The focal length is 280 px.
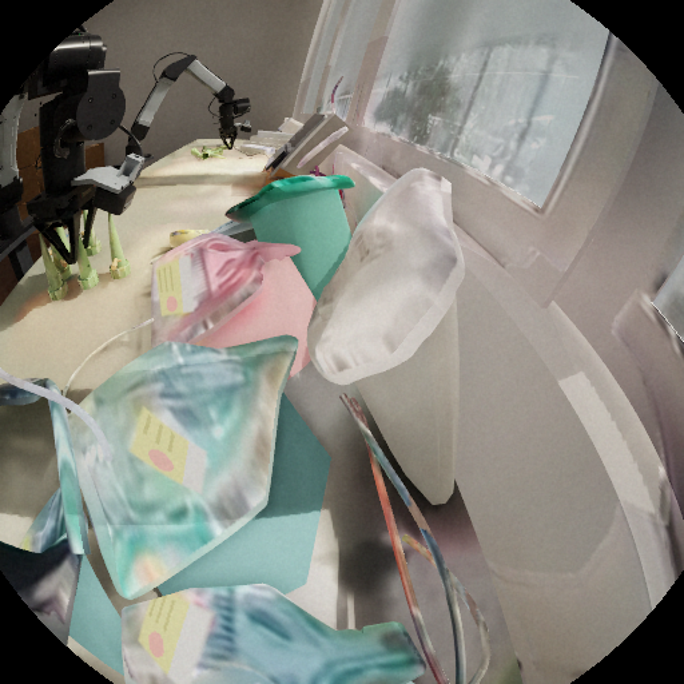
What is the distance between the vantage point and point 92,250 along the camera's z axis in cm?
31.6

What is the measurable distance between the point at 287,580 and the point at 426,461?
0.434ft

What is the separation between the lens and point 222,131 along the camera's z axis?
0.839 meters

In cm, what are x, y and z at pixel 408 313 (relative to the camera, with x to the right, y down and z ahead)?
(3.0, -1.3, 12.4)

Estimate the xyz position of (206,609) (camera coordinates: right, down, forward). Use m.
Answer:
(-0.080, 0.158, 0.099)

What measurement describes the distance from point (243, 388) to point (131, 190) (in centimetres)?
26.1

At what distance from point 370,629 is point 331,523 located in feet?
0.291

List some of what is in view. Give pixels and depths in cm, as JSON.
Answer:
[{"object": "white cable", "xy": [48, 394], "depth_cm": 9.5}, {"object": "translucent plastic bag", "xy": [380, 306], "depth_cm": 14.0}, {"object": "green plastic bag", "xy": [297, 209], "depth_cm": 29.3}]

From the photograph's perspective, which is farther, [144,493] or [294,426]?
[294,426]

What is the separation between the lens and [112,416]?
16.9 centimetres

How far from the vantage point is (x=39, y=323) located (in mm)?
211

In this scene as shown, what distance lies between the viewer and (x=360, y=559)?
166 mm

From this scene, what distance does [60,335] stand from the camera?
0.705 feet

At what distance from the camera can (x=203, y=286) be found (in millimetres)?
277

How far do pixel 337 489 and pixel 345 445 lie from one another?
4.1 cm

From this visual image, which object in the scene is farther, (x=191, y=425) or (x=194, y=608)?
(x=191, y=425)

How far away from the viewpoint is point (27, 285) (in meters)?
0.240

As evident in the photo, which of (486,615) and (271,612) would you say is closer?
(271,612)
